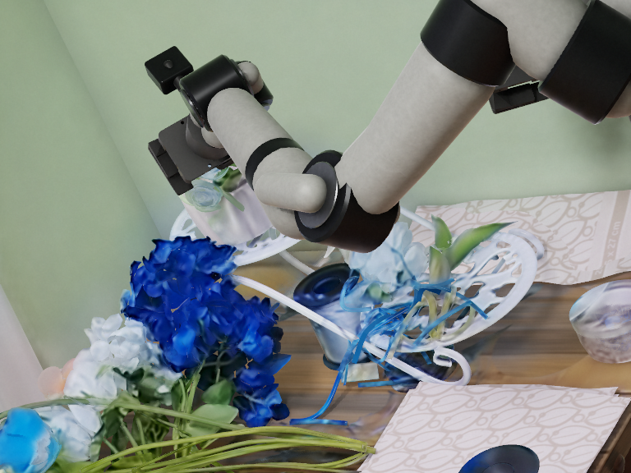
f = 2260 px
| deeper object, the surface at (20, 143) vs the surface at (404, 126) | the surface at (20, 143) |
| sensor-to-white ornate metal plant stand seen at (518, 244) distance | 2.64 m |
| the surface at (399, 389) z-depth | 2.61 m |
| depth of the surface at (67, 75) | 2.97 m |
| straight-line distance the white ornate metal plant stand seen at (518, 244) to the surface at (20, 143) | 0.68 m |
